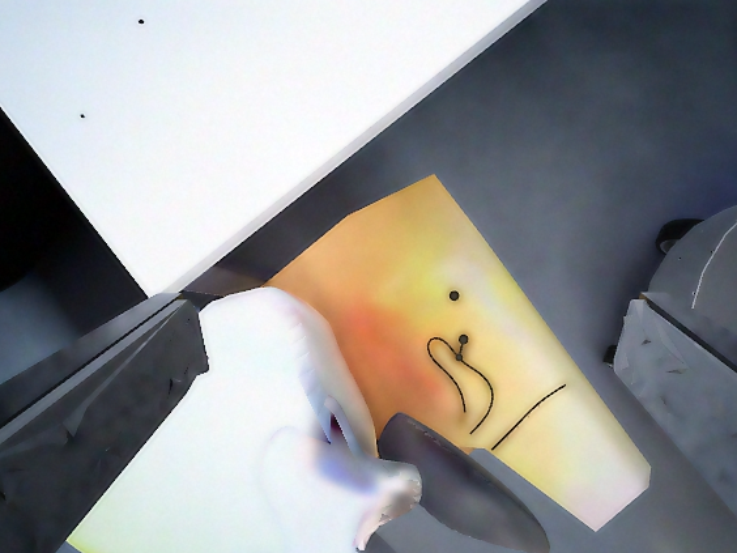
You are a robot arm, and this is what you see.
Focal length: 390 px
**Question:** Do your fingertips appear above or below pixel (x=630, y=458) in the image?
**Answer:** above

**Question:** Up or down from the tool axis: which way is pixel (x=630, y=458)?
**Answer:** down

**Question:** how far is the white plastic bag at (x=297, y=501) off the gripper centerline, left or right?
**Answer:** 2.6 inches to the left

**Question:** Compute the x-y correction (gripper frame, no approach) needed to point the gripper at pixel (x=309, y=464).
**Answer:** 2.4 inches to the left, 5.7 inches down

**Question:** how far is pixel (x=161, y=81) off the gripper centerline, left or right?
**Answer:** 7.3 inches to the left

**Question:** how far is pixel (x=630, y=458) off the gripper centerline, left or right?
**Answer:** 8.7 inches to the right

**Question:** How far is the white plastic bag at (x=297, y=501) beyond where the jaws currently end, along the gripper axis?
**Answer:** 3.6 inches

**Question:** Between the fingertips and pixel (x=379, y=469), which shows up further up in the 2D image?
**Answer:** the fingertips

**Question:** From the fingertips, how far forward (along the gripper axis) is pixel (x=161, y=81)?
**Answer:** 10.5 inches

